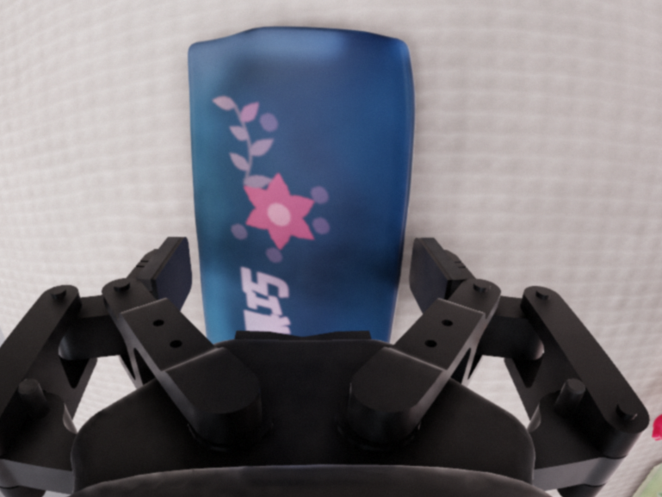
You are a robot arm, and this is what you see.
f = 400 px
The distance from the camera to the dark blue case at [333, 241] is 14.3 centimeters.
From the lens, point [213, 108] is about 12.9 centimeters away.
Measured point to point, the green snack bag at [650, 494] and point [289, 130] are 36.5 centimeters apart.
Relative to the camera, point [289, 130] sits at a depth of 12.9 centimeters.
The green snack bag at [650, 494] has a depth from the camera of 19.9 centimeters.
The real-world distance between the dark blue case at [333, 241] and point [427, 314] is approximately 6.4 centimeters.
